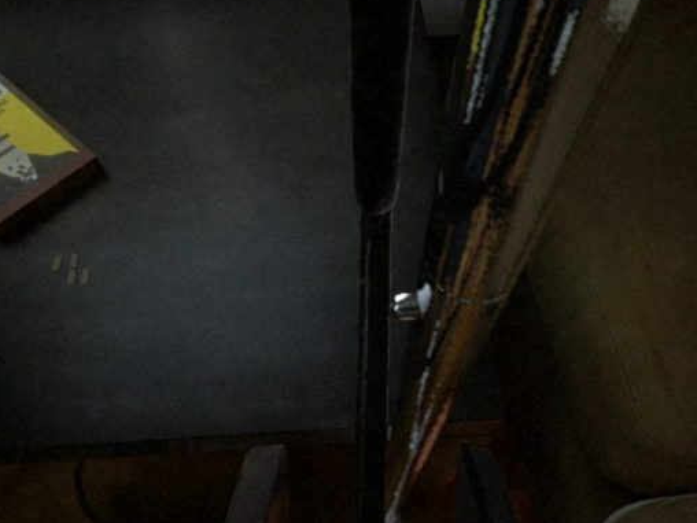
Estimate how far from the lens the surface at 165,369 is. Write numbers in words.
four hundred twenty-seven millimetres
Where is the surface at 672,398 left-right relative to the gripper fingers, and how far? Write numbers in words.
right two hundred twenty-three millimetres
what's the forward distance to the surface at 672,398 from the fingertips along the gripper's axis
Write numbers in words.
two hundred seventy-four millimetres
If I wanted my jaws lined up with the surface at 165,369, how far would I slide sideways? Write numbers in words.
left one hundred fifty-three millimetres
